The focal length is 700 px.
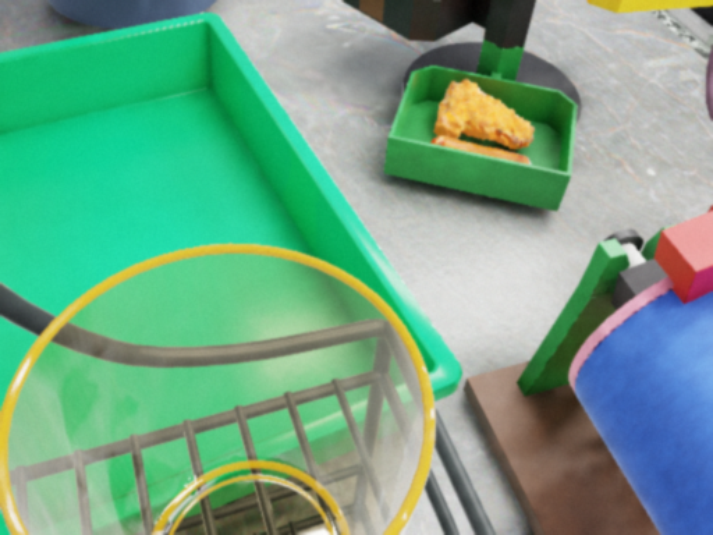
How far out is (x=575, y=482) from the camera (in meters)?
0.364

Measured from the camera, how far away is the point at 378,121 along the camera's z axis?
572 mm

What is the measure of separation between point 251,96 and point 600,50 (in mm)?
358

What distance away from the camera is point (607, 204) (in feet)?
1.722

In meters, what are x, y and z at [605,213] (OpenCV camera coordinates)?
(0.185, -0.040, 0.518)

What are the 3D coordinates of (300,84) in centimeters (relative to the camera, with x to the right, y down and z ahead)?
(-4.8, -15.7, 60.0)

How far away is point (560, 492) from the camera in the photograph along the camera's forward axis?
0.360 meters

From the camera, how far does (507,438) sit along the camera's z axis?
378 millimetres

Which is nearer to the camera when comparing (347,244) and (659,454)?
(659,454)

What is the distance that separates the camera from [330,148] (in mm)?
547

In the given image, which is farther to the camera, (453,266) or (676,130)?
(676,130)

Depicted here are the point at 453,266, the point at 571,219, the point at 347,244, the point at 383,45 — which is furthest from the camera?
the point at 383,45

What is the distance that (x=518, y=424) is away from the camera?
1.260 feet

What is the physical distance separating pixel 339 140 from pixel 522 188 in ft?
0.501

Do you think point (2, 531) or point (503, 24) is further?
point (503, 24)

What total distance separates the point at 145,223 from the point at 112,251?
3.1 centimetres

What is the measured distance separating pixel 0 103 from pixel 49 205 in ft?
0.312

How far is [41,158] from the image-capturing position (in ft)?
1.695

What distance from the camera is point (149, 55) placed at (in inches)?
21.34

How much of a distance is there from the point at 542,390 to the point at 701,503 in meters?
0.157

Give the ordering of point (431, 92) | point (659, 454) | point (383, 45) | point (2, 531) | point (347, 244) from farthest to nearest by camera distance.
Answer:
point (383, 45) → point (431, 92) → point (347, 244) → point (2, 531) → point (659, 454)

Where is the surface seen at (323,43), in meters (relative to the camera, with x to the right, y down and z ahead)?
(-0.030, -0.206, 0.642)

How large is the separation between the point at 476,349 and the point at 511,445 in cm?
7.3
